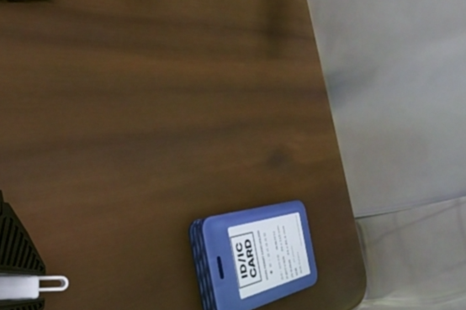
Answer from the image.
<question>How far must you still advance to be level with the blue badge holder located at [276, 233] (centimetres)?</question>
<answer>14.8</answer>
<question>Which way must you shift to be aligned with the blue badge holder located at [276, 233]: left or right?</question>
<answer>right</answer>
